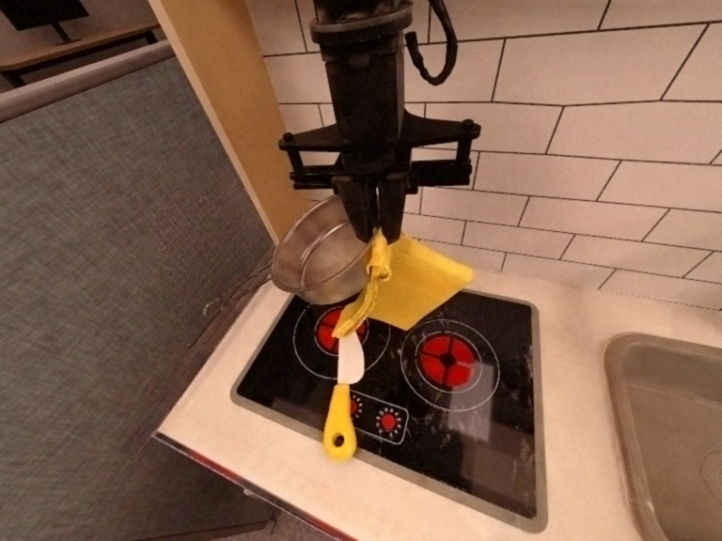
At what distance from the camera does the silver pot near (340,258) appear (centimeters)? Format: JSON
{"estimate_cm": 21.7}
Would you say the toy knife near (355,361) lies more than 50 cm from where the camera is? Format: JSON
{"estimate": false}
What's the distance from my viewpoint to the yellow cloth near (413,271) (centimeters)? Format: JSON
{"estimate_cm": 20.7}
The point at (208,243) — depth (centimeters)? Format: JSON
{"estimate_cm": 36.6}
how much farther is the point at (176,130) compared to the point at (82,162)
Give it in centimeters. Format: JSON
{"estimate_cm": 6.7}
Which is farther out, the point at (326,118) or the point at (592,167)? Format: JSON
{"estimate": "point at (326,118)"}
